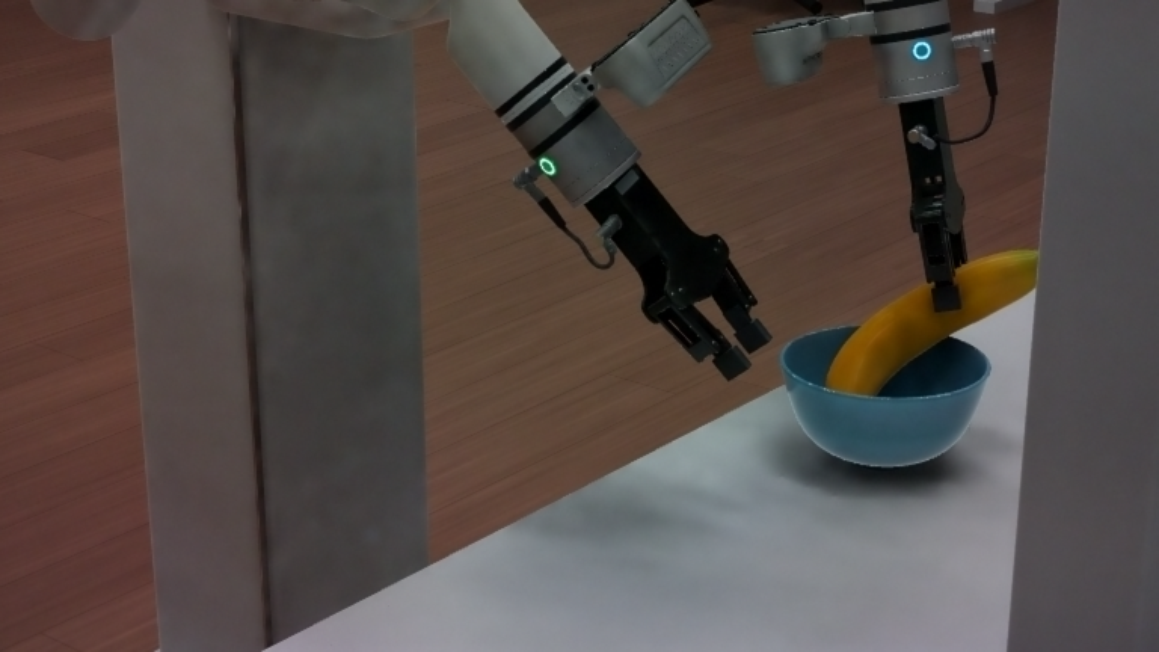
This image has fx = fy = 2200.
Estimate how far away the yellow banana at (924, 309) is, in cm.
161.1
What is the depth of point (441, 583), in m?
1.41
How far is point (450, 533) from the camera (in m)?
3.19
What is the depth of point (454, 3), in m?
1.40
